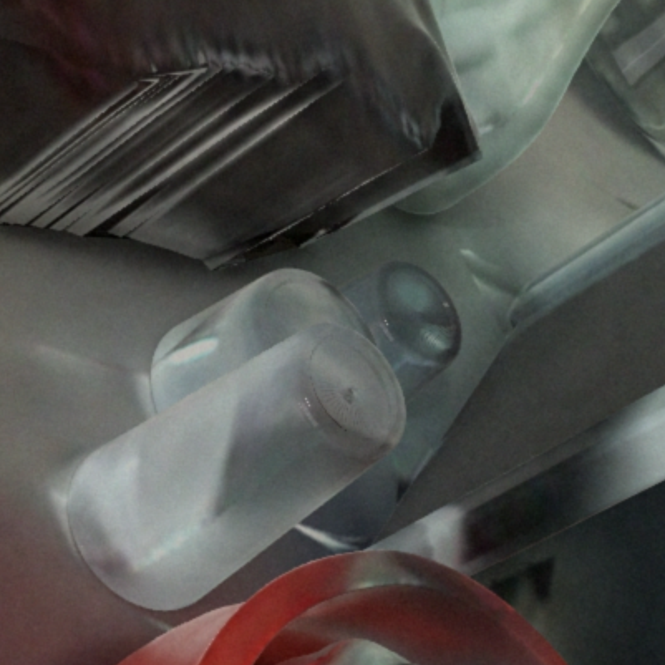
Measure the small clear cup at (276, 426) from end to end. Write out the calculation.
True size ≈ 9.5 cm
Endpoints: (89, 567), (379, 350)
Size in pixels = √((379 − 89)² + (567 − 350)²) = 362 px
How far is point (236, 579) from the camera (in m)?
0.414
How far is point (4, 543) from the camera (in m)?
0.366
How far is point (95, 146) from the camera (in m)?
0.372
